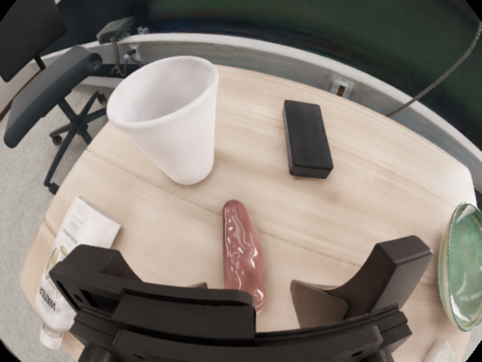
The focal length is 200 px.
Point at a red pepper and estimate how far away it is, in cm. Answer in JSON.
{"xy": [241, 248], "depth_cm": 17.8}
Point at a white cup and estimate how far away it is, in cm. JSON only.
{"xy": [165, 113], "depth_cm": 22.0}
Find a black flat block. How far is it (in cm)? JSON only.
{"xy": [307, 136], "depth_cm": 24.9}
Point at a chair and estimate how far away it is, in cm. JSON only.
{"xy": [41, 103], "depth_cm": 40.0}
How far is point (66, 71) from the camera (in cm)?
43.5
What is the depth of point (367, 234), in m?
0.211
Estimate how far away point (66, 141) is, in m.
0.730
